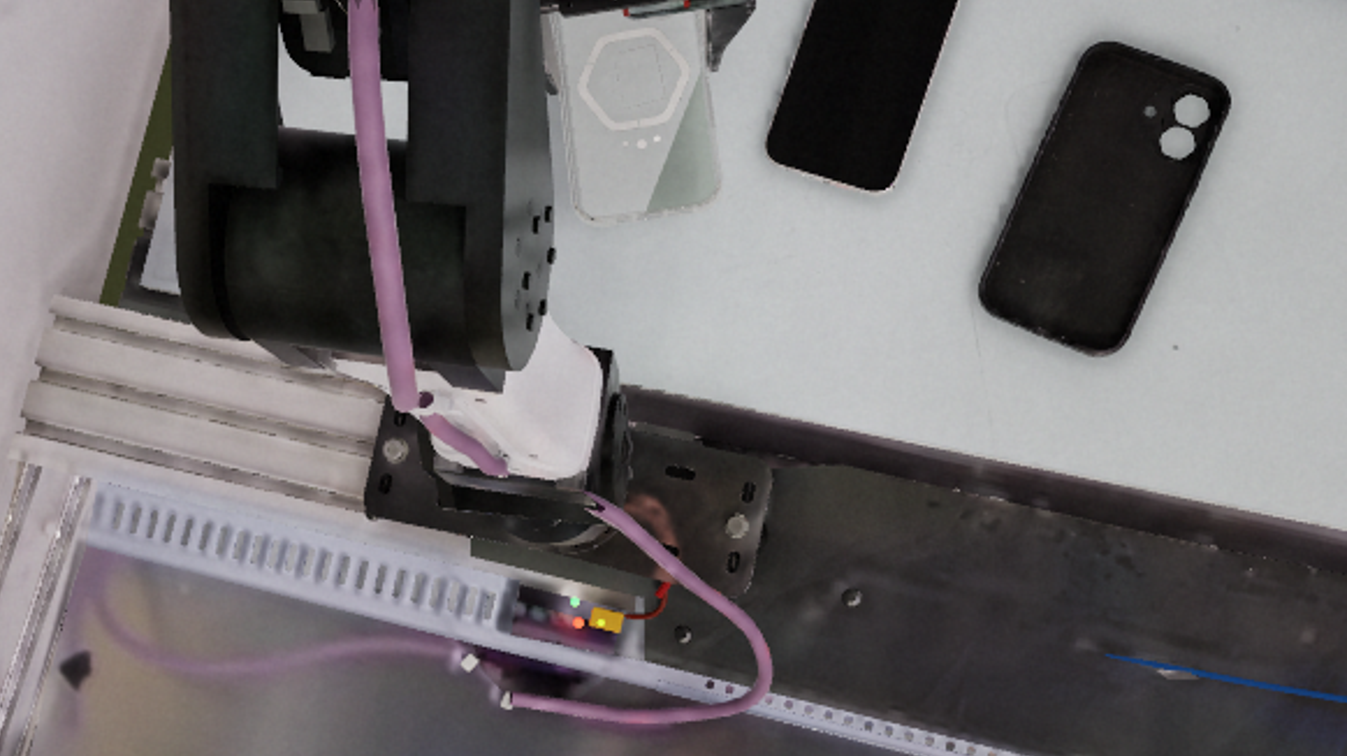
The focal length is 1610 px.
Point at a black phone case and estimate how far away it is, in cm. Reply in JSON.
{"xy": [1109, 168], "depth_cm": 80.9}
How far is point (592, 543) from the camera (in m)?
0.791
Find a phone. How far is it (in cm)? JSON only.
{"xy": [861, 68], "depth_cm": 83.2}
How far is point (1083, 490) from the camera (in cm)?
80.9
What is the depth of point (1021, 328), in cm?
80.3
